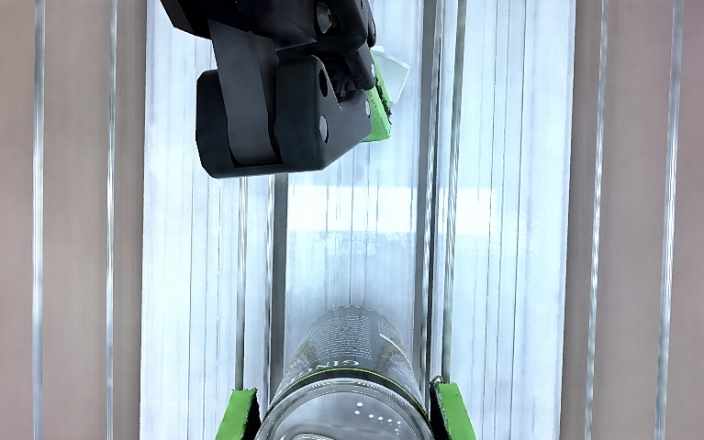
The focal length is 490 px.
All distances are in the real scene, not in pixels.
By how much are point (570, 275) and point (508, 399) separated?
72mm

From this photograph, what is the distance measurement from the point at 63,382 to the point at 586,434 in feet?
0.869

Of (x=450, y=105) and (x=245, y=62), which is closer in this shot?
(x=245, y=62)

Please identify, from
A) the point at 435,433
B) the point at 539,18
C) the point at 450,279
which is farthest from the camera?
the point at 539,18

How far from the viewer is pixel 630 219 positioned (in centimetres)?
25.6

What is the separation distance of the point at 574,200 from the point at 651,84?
0.071 metres

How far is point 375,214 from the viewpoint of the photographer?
0.247 metres

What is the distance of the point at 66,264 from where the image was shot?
10.22 inches

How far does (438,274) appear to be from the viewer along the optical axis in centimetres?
24.8

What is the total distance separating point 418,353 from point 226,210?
124 mm

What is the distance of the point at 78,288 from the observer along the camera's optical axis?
0.853ft

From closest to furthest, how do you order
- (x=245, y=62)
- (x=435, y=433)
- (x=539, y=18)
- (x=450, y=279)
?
1. (x=245, y=62)
2. (x=435, y=433)
3. (x=450, y=279)
4. (x=539, y=18)

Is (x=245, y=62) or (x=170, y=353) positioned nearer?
(x=245, y=62)

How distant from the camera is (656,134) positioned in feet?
0.835

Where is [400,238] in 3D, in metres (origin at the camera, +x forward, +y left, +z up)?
(0.248, -0.025, -0.010)

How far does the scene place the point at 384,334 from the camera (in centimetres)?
19.4

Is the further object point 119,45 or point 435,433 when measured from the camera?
point 119,45

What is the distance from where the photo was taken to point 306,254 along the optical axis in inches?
9.78

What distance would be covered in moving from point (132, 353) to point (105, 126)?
121 mm

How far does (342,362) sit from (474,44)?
0.176m

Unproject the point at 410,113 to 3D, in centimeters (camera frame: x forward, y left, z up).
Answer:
(24.6, -3.0, 5.4)

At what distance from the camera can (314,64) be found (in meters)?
0.100

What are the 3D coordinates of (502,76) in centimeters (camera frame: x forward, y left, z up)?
(24.5, -7.5, 7.2)
